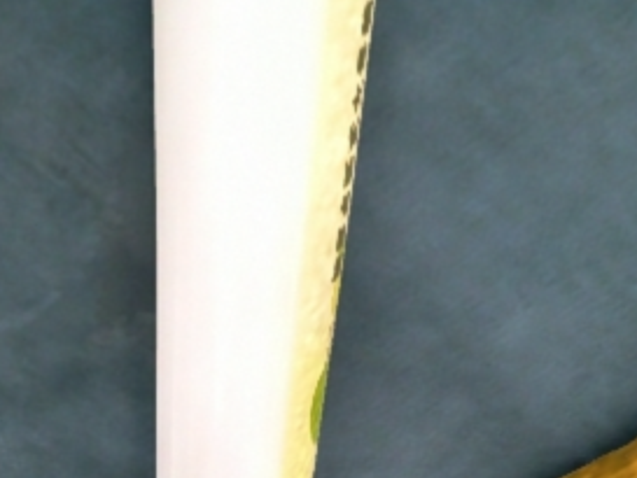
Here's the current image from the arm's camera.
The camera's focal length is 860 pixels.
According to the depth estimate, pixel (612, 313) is 8.7 inches from the camera.
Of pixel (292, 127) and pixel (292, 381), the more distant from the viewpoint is pixel (292, 381).
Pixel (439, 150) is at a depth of 7.6 inches.
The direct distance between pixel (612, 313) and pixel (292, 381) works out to 3.6 inches.
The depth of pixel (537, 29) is 7.0 inches.
